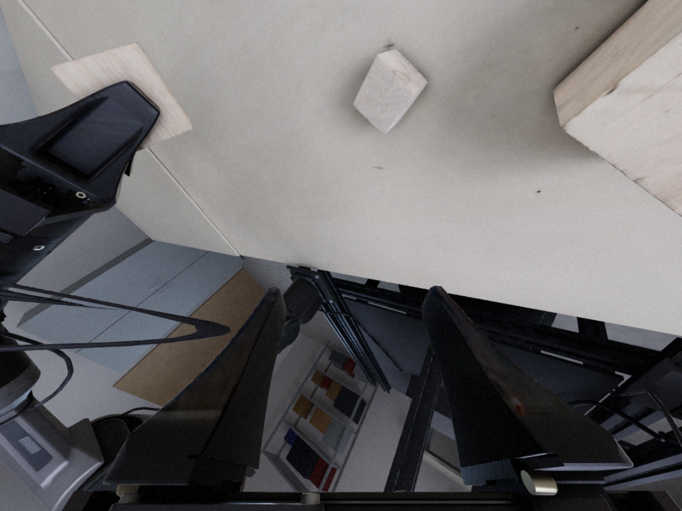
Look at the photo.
- Measure how far the surface at x=509, y=416 and the wooden cube near x=172, y=115 are from each other. Measure in centimetres. Leave out the unit.
= 24.8
- I'm trying to figure out how much farther back the wooden cube near x=172, y=115 is than the surface at x=509, y=416. Any idea, in centimetres? Leave out the unit.
= 9.3
- Are the camera and the surface at x=50, y=50 separated by more than 110 cm?
= No
- For this image, determine the depth of the surface at x=527, y=239. Measure in centimetres. Leave out the unit.
= 22.2
- Depth of the surface at x=99, y=124 from the viewer, in centimetres? Leave out the unit.
= 13.3
- Where along the depth axis is the surface at x=514, y=373, counting from the camera, in centimetres? Leave out the unit.
= 7.1
- How far from the camera would you say the surface at x=669, y=178 is, in centimetres? Leave out the unit.
= 9.7
- i need the depth for the surface at x=487, y=2
Measure in centimetres. Leave out the unit.
= 13.7
